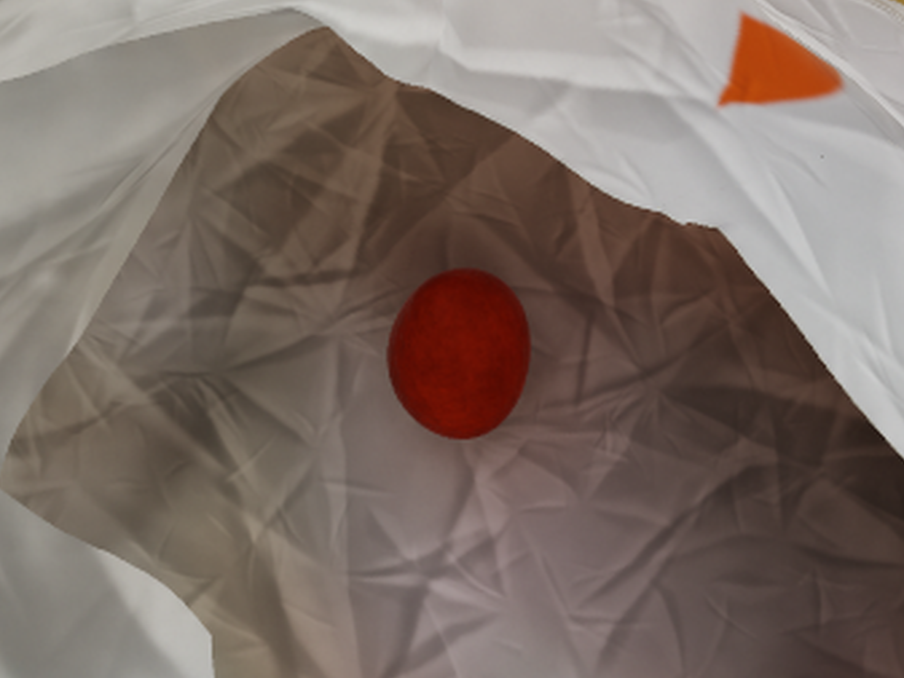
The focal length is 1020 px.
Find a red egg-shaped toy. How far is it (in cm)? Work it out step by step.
Location: (449, 373)
Endpoints: (458, 268), (458, 439)
Apparent span = 439 - 268 = 171 px
Real span ~ 4.9 cm
Depth = focal length * real span / apparent span = 1020 * 4.9 / 171 = 29.2 cm
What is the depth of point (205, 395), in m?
0.299
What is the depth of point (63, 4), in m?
0.148
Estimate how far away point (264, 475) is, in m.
0.298
